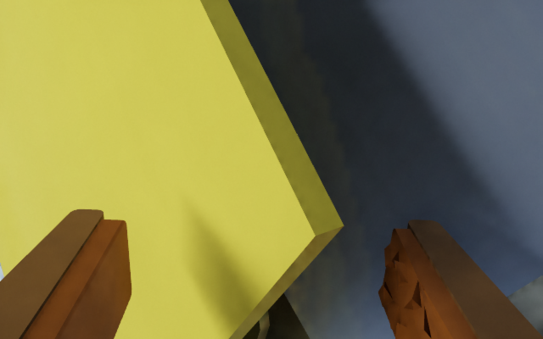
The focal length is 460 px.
<question>Does the end effector have to travel left to line up with the spot at pixel x=16, y=205? (yes/no)</question>
<answer>yes</answer>
<question>What left-right and up-down translation of the end effector aligns it with the spot at pixel x=149, y=135, leaving depth alone? Roughly is fine.</question>
<answer>left: 2 cm / up: 1 cm</answer>
<question>Looking down from my wrist, is the spot at pixel x=156, y=209 off to my left? (yes/no)</question>
<answer>yes</answer>
<question>how far forward must the claw go to be level with the spot at pixel x=156, y=209
Roughly is fine.</question>
<answer>~2 cm</answer>
<question>How far must you still advance to be level with the spot at pixel x=16, y=205? Roughly is fine.</question>
<answer>~19 cm</answer>
